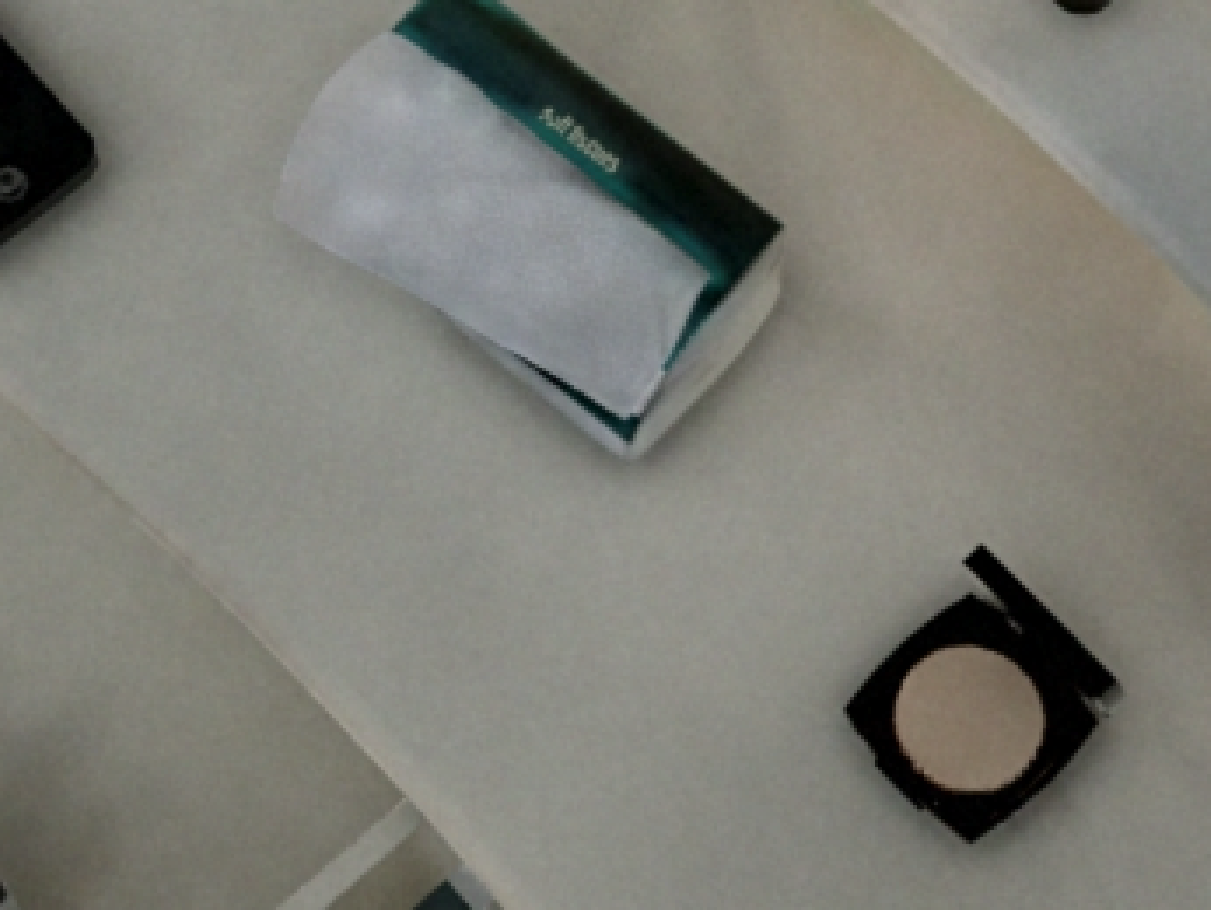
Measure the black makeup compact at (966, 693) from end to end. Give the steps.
Physical size: about 6.7 cm
Edge pixels: (910, 637), (1052, 779)
Size in the image = sqrt((1052 - 910)^2 + (779 - 637)^2) = 201 px
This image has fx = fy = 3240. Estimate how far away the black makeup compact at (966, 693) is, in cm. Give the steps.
Depth = focal length * physical size / size in the image = 3240 * 6.7 / 201 = 108.0 cm
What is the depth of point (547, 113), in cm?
112.0
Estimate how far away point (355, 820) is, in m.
1.224
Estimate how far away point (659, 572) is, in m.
1.123
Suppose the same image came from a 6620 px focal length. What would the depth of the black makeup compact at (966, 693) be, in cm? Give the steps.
Depth = focal length * physical size / size in the image = 6620 * 6.7 / 201 = 220.7 cm
